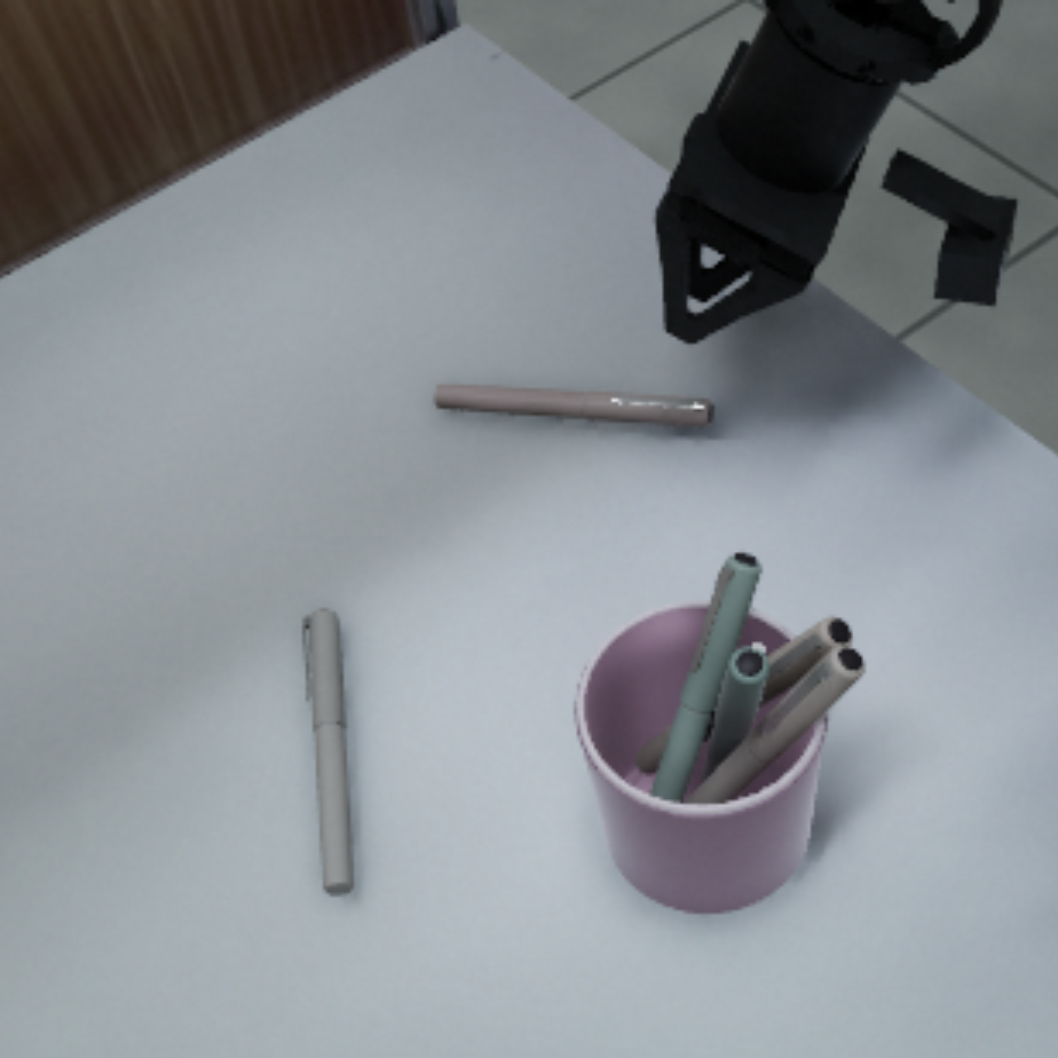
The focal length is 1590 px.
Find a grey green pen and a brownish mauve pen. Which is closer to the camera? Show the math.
Grey green pen: pixel (678, 753), depth ≈ 61.3 cm
Brownish mauve pen: pixel (510, 403), depth ≈ 78.6 cm
Compare the depths: 61.3 < 78.6
Closer: grey green pen
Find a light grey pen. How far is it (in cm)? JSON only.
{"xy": [334, 839], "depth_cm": 65.5}
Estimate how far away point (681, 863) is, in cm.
59.4
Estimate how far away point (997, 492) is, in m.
0.738
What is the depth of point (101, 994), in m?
0.640
